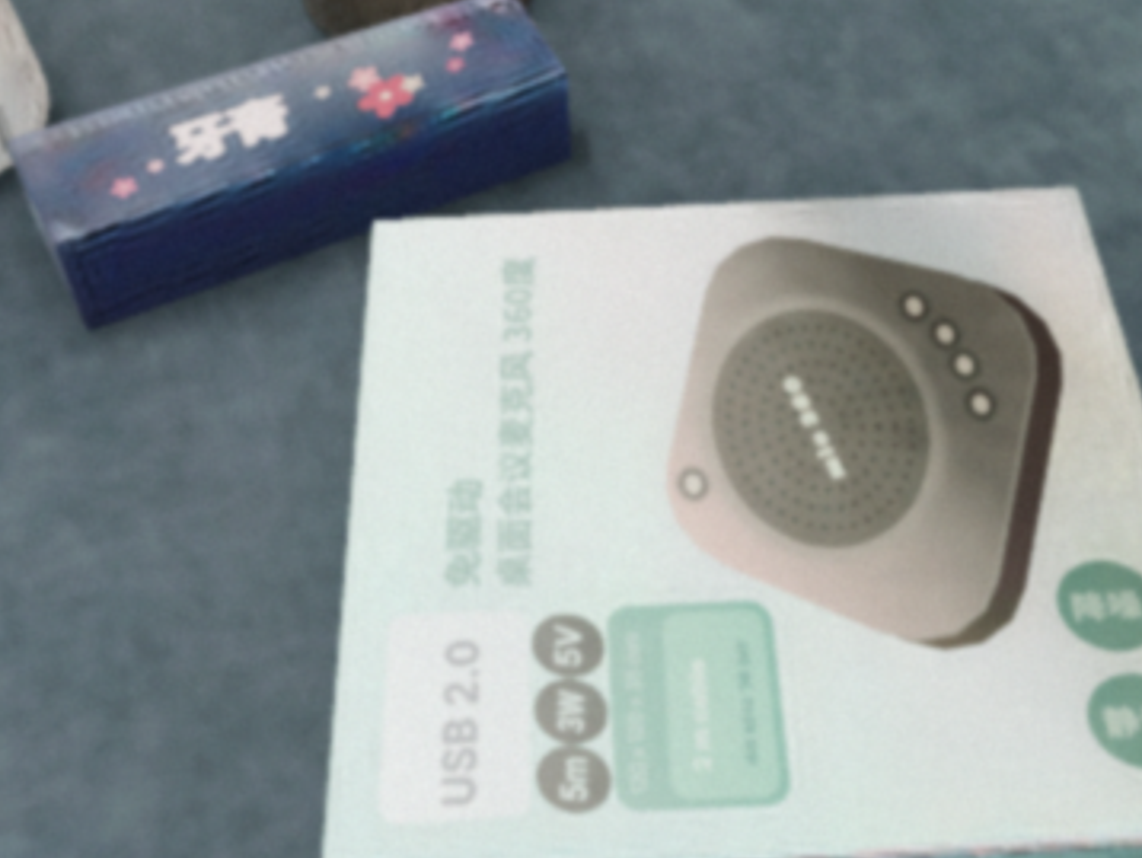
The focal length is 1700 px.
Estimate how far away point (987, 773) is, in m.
0.292
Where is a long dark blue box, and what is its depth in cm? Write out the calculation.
Location: (231, 141)
Edge pixels: (44, 236), (560, 64)
Size in pixels = √((560 − 44)² + (236 − 64)²) = 544 px
True size ≈ 15.8 cm
Distance = focal length × true size ÷ size in pixels = 1700 × 15.8 ÷ 544 = 49.4 cm
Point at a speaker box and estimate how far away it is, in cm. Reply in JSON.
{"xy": [920, 728], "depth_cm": 29.8}
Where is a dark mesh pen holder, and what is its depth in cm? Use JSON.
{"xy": [336, 17], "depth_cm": 57.6}
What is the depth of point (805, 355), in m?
0.355
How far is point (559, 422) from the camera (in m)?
0.344
